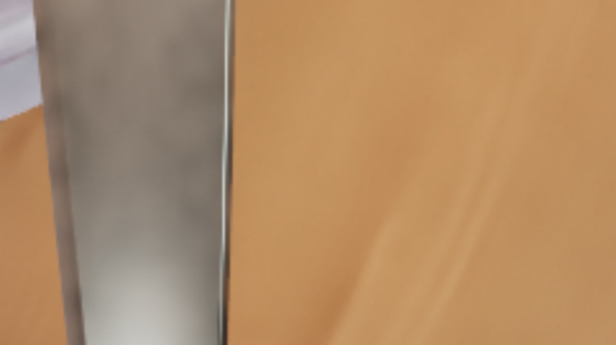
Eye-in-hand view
point (226, 169) z distance from camera (millimeters)	80
measured depth of point (550, 295) (millimeters)	255
range to point (310, 272) (millimeters)	248
point (192, 218) z distance from camera (millimeters)	80
Euclidean point (550, 295)–point (346, 72) (millimeters)	58
3D dist point (192, 218) to point (489, 238) (millimeters)	176
